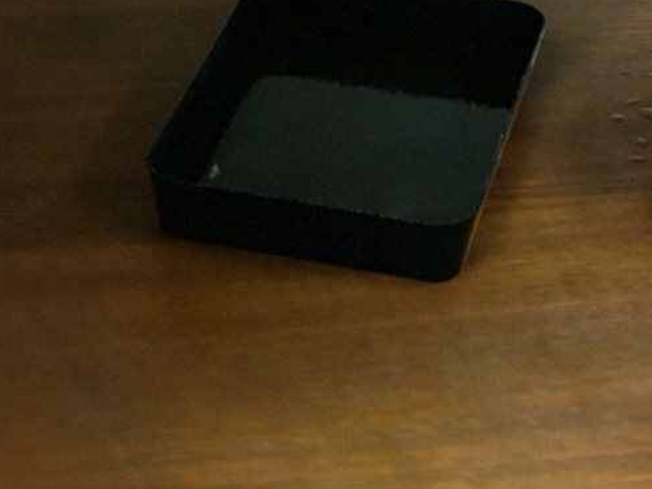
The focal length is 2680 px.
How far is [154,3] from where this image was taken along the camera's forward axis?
170.9 cm

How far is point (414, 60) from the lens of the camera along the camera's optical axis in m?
1.646

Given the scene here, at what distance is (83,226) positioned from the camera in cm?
148.4

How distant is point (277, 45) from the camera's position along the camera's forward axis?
1.654m

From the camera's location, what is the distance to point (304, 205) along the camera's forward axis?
1.430m

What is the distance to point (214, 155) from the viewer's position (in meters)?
1.541

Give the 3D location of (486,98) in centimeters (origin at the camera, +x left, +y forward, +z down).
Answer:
(-9.6, 160.9, -8.8)

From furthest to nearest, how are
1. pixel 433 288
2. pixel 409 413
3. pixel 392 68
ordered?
pixel 392 68 > pixel 433 288 > pixel 409 413

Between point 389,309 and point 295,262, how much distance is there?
0.066 metres

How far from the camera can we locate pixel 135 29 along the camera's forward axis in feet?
5.506

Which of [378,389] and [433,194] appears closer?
[378,389]

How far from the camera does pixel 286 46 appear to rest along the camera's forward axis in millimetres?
1653

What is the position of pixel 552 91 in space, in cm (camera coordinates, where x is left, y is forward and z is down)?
(-13.8, 163.3, -9.3)

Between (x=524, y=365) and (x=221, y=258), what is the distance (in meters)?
0.184

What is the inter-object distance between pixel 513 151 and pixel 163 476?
0.371m

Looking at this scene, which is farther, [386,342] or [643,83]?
[643,83]

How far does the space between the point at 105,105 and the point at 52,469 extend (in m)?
0.354

